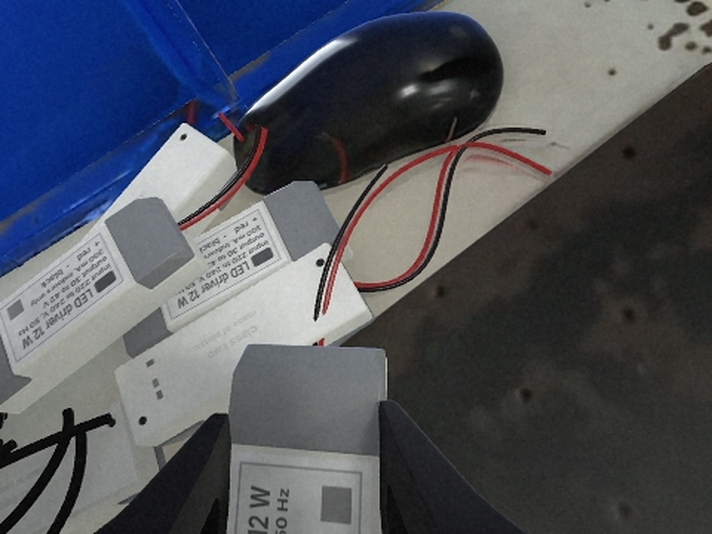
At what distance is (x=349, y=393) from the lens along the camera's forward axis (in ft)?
0.328

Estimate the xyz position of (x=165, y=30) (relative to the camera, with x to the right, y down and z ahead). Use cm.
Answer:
(-7.6, -9.4, 20.1)

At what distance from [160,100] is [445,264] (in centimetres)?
14.6

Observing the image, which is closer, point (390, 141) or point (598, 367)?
point (598, 367)

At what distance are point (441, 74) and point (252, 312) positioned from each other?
4.33 inches

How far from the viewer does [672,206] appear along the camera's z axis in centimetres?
17.5

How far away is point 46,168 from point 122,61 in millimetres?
64

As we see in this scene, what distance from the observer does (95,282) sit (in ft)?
0.562

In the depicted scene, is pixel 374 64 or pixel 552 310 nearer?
pixel 552 310

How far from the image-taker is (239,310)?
180 mm

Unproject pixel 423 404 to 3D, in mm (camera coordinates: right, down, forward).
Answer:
(21, 44, 170)

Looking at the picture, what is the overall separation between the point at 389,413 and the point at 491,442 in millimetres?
85

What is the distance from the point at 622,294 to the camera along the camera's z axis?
0.555ft

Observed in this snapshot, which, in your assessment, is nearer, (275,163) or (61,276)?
(61,276)

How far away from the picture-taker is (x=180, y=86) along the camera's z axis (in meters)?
0.225

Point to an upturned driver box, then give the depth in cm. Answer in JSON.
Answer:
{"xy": [198, 373], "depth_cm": 17.5}

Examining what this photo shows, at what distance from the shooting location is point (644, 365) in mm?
161

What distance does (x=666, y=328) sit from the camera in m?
0.163
